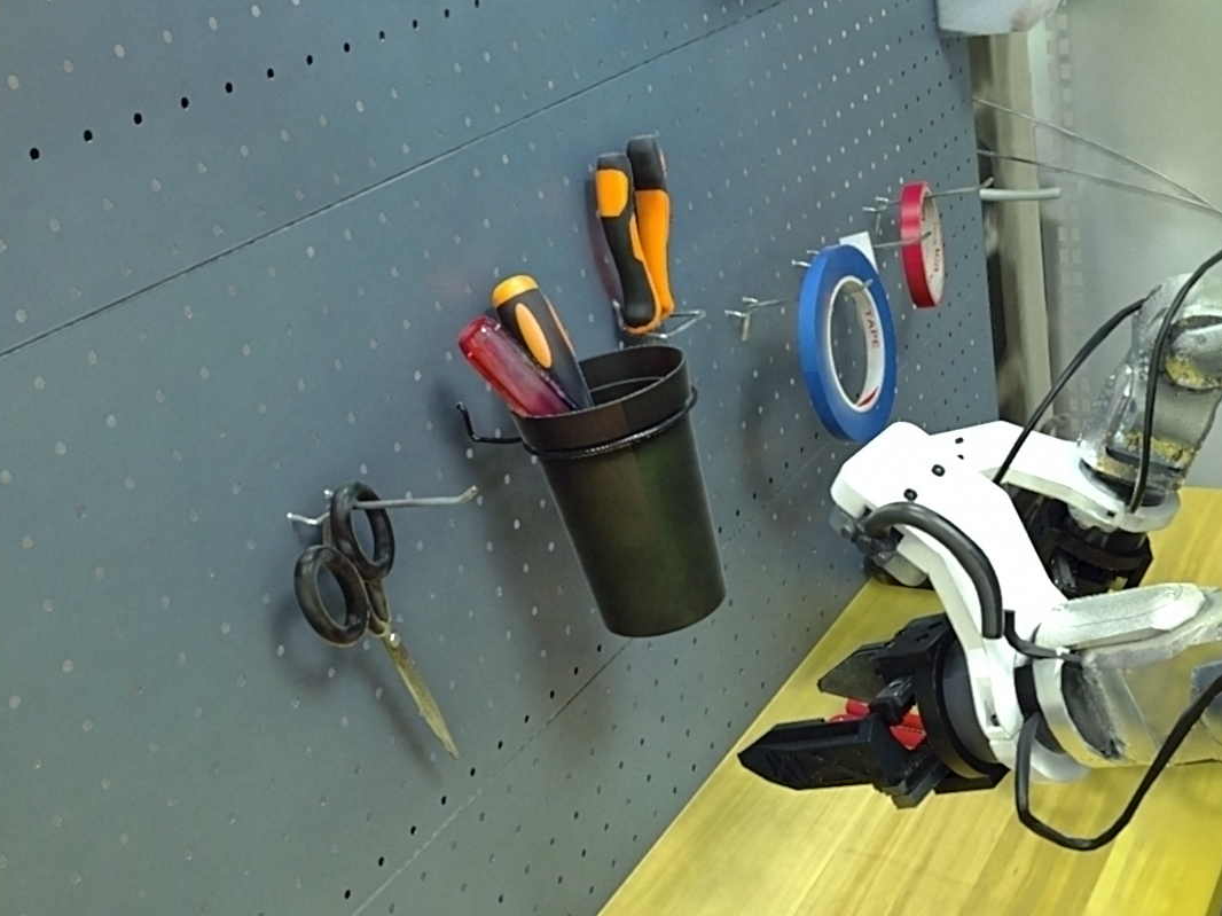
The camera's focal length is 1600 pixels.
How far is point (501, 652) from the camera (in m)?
0.804
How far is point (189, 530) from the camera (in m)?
0.623
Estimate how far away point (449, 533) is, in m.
0.763
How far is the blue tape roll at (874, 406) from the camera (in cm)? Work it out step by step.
Physical size ≈ 11.8 cm
Edges: (837, 245), (857, 443)
Size in pixels = √((857 − 837)² + (443 − 245)²) = 199 px
Depth = focal length × physical size ÷ size in pixels = 1600 × 11.8 ÷ 199 = 94.9 cm
